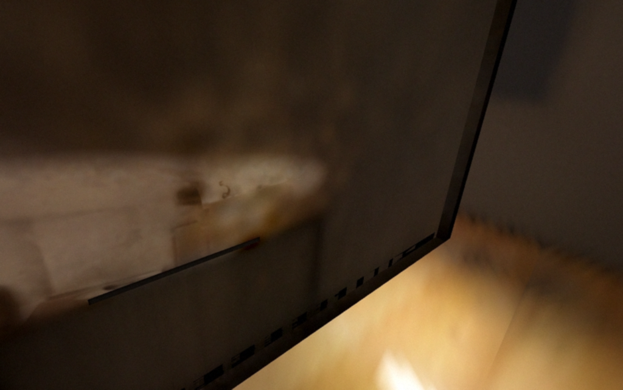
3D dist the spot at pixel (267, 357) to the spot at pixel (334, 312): 0.53 m
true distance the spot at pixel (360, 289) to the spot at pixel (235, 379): 1.04 m
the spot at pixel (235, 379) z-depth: 1.53 m
